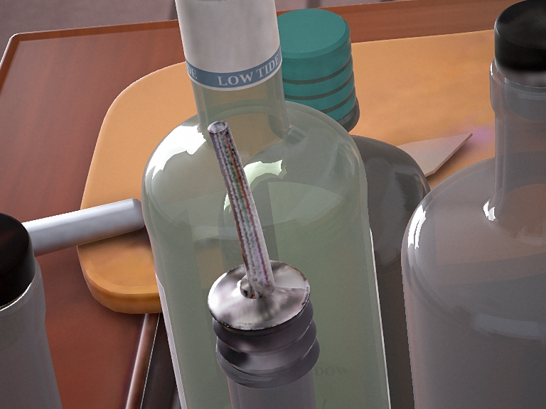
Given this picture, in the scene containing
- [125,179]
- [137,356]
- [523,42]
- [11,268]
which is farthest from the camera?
[125,179]

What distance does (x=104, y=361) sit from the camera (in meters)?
0.77

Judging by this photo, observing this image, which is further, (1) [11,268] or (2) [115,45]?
(2) [115,45]

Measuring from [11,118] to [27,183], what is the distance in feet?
0.23

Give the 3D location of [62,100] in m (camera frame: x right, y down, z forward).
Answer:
(-0.128, -0.063, 0.958)

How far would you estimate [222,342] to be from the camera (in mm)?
446

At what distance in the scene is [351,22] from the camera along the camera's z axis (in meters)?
0.98

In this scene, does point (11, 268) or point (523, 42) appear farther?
point (523, 42)

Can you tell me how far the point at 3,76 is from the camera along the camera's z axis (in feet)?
3.24

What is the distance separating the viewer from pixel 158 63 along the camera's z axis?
3.202 feet

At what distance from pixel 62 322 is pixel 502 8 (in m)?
0.35

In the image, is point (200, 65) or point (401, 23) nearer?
point (200, 65)

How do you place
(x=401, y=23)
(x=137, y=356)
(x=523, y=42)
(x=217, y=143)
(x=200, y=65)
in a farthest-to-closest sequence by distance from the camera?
1. (x=401, y=23)
2. (x=137, y=356)
3. (x=200, y=65)
4. (x=523, y=42)
5. (x=217, y=143)

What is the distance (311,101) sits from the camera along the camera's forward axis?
591 millimetres

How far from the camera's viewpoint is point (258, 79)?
49.2cm

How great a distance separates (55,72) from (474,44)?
0.861 feet

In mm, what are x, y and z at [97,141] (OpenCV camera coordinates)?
(-99, -35, 887)

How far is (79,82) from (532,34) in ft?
1.85

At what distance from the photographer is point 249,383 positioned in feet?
1.46

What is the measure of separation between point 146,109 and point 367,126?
5.20 inches

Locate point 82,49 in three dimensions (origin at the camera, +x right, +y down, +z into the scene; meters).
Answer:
(-0.121, -0.098, 1.003)

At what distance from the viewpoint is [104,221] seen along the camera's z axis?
80.6 centimetres

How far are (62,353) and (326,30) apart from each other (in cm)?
26.2
